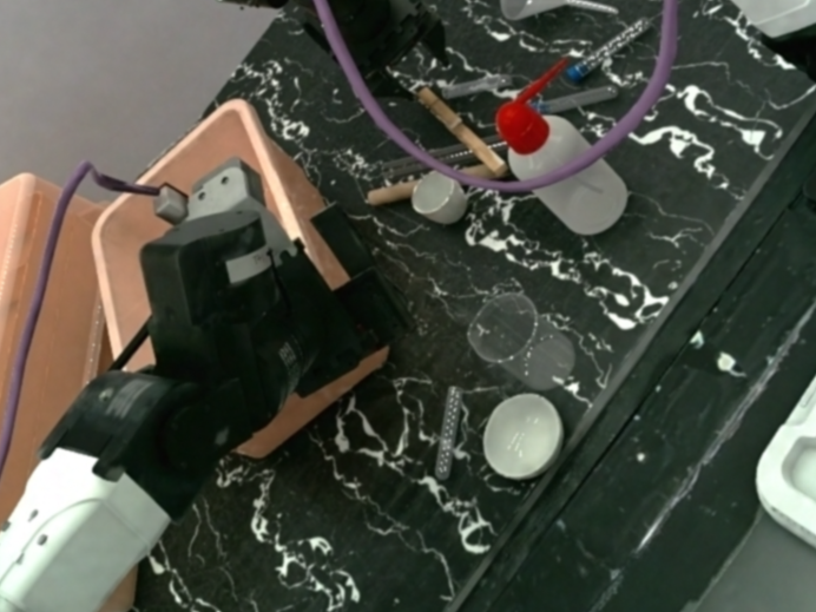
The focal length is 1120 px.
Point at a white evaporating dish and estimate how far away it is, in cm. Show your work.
Location: (512, 449)
Edge pixels: (523, 394), (523, 478)
Size in the image = 478 − 394 = 84 px
Actual size ≈ 6.7 cm
Distance = focal length × actual size / size in the image = 1120 × 6.7 / 84 = 89.3 cm
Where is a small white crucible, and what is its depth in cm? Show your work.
Location: (435, 192)
Edge pixels: (415, 186), (465, 210)
Size in the image = √((465 − 415)² + (210 − 186)²) = 55 px
Actual size ≈ 5.2 cm
Distance = focal length × actual size / size in the image = 1120 × 5.2 / 55 = 105.9 cm
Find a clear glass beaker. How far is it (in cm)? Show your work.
Location: (494, 331)
Edge pixels: (483, 306), (561, 384)
Size in the image = √((561 − 483)² + (384 − 306)²) = 110 px
Actual size ≈ 8.6 cm
Distance = focal length × actual size / size in the image = 1120 × 8.6 / 110 = 87.6 cm
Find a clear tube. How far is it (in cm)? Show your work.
Location: (449, 436)
Edge pixels: (441, 479), (456, 386)
Size in the image = √((456 − 441)² + (479 − 386)²) = 94 px
Actual size ≈ 7.7 cm
Distance = focal length × actual size / size in the image = 1120 × 7.7 / 94 = 91.7 cm
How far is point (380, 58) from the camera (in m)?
0.968
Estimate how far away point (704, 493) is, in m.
0.761
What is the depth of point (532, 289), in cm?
93.8
